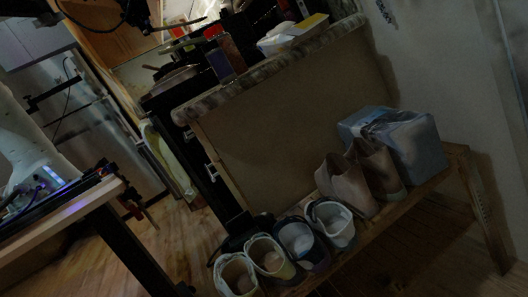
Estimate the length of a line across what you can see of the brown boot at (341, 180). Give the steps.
Real size: about 16.3 cm
Endpoints: (319, 167), (375, 200)
Apparent size = sqrt((375 - 319)^2 + (200 - 167)^2) = 65 px
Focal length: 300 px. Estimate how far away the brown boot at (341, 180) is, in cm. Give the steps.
Distance from the camera = focal length * real size / apparent size = 300 * 16.3 / 65 = 75.2 cm
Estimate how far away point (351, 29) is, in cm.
88.2
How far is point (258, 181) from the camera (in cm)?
87.6
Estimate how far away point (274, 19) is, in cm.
119.0
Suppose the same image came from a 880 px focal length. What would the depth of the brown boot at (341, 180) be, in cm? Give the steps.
Distance from the camera = focal length * real size / apparent size = 880 * 16.3 / 65 = 220.7 cm
